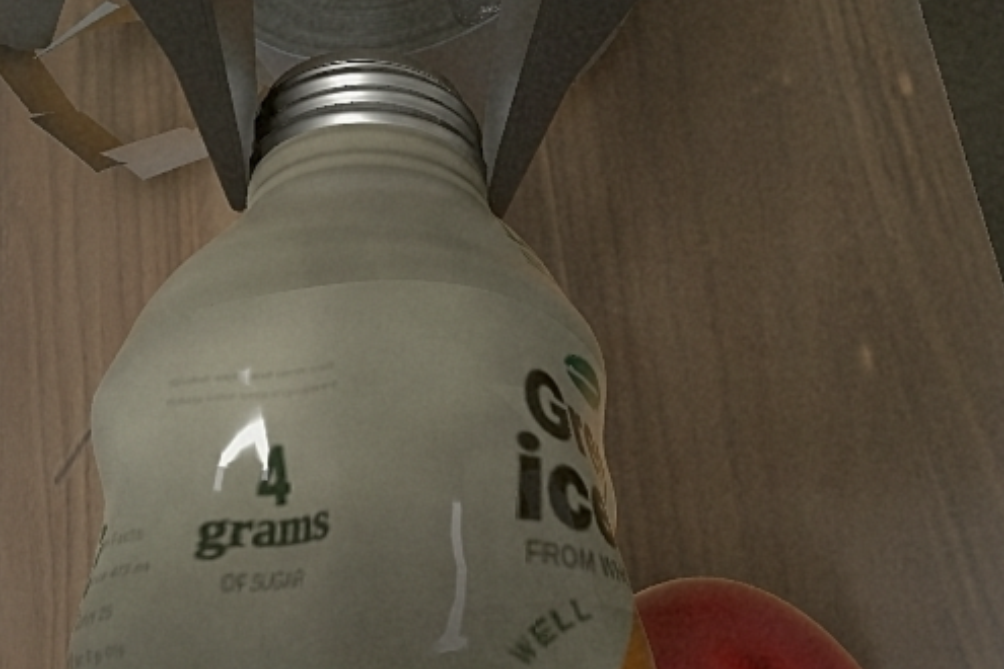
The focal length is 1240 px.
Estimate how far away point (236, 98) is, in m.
0.169
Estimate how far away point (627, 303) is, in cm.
35.0
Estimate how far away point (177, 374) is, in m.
0.148
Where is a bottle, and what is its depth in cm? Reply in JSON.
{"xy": [455, 647], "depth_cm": 12.7}
